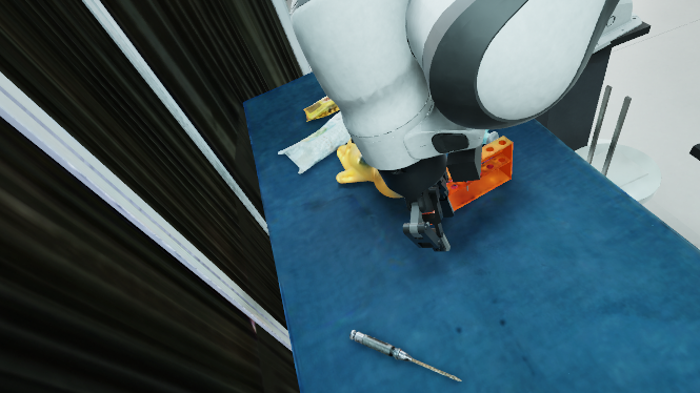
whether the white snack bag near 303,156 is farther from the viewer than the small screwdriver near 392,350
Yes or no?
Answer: Yes.
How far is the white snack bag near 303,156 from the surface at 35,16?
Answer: Around 50.7cm.
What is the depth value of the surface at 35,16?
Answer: Around 56.0cm.
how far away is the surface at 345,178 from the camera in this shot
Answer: Around 74.4cm.
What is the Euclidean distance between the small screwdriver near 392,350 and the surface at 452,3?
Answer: Around 45.2cm.
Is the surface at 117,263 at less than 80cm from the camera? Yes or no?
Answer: Yes.
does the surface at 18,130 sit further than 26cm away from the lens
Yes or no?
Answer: Yes.
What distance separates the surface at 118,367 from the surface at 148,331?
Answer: Around 7.6cm.
